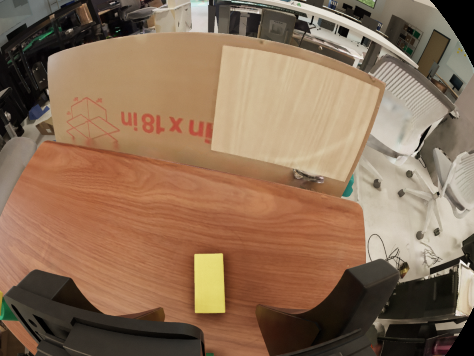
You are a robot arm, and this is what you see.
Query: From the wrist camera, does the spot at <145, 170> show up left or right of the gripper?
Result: My answer: left.
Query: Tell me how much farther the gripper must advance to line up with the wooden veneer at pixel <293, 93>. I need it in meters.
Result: Approx. 0.129 m.
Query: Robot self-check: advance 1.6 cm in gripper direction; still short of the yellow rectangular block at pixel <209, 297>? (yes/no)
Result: Yes
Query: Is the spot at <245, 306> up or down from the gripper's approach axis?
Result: It's down in the gripper's frame.
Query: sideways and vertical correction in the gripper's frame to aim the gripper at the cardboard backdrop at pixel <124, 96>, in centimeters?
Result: Move 12.9 cm left and 20.0 cm up.
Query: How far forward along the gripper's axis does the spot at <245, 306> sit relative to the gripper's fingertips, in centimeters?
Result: 3.1 cm in the pointing direction.
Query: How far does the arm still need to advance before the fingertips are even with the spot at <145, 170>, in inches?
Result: 6.0 in ahead.
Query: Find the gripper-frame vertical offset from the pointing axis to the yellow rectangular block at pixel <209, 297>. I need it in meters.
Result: Shift 0.014 m down.
